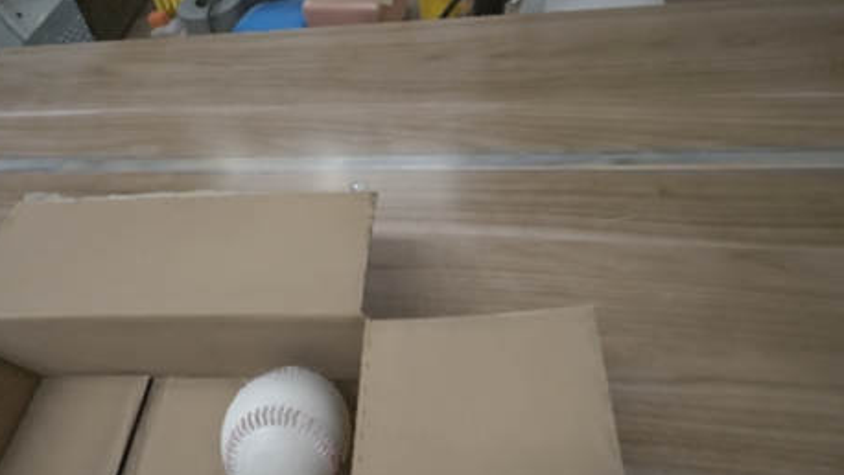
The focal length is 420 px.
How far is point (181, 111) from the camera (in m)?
0.520
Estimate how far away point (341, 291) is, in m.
0.225
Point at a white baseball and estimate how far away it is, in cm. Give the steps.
Pixel: (281, 429)
Endpoints: (221, 436), (349, 436)
Span in the image = 349 − 221 = 128 px
Physical span ≈ 6.8 cm
Distance from the camera = focal length × physical span / span in the image = 420 × 6.8 / 128 = 22.3 cm
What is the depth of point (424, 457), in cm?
17.0
